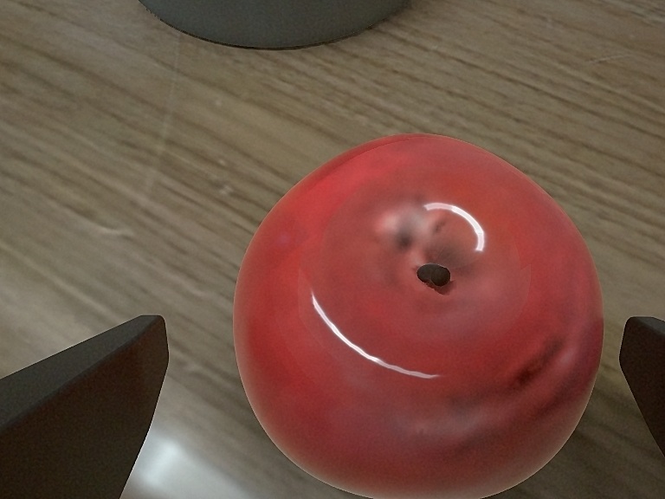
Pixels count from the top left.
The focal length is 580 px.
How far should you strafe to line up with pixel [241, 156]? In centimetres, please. Left: 4.3 centimetres
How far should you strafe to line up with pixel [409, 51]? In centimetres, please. Right: 1.4 centimetres
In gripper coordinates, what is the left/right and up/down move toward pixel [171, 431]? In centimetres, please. Left: 5.4 centimetres, down: 4.3 centimetres
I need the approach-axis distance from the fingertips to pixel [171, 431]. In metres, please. 0.026 metres
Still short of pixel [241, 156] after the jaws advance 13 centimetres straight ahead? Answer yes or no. No
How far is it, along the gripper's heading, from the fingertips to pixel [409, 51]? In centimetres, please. 11.7 centimetres
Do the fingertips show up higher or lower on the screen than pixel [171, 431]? Higher
